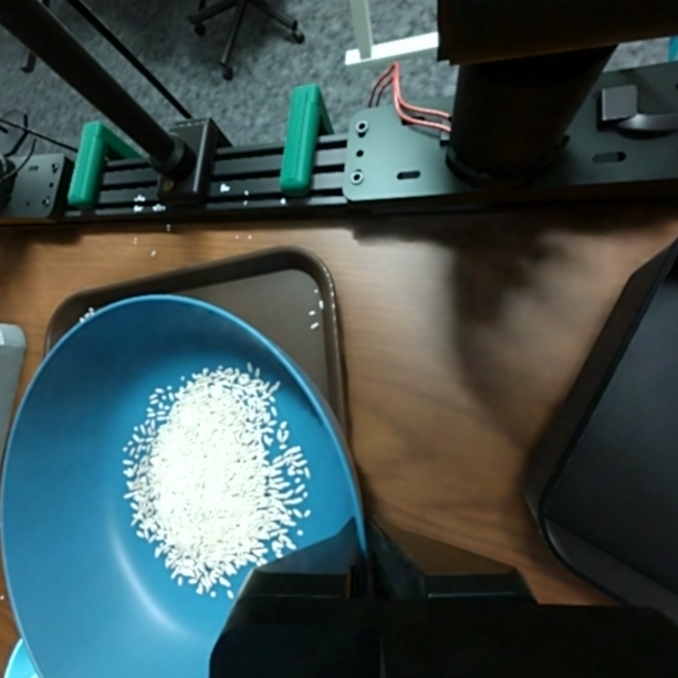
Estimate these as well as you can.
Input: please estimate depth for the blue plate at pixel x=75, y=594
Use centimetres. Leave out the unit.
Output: 15.6
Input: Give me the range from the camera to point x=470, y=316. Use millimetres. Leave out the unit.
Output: 191
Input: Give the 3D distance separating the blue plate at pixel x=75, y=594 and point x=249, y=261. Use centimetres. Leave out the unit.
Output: 23.1
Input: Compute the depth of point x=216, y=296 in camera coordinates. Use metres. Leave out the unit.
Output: 0.247
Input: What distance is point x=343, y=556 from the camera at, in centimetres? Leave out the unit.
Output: 6.2
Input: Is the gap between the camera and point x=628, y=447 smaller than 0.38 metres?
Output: yep
